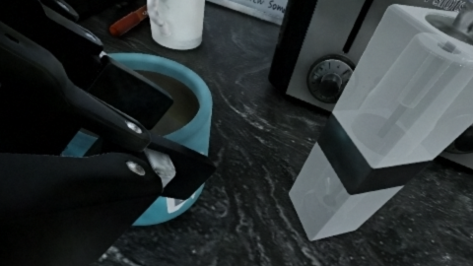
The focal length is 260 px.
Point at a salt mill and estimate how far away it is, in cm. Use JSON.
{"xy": [407, 70], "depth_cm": 10.8}
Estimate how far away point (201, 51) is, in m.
0.348
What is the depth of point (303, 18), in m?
0.242
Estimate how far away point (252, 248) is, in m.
0.189
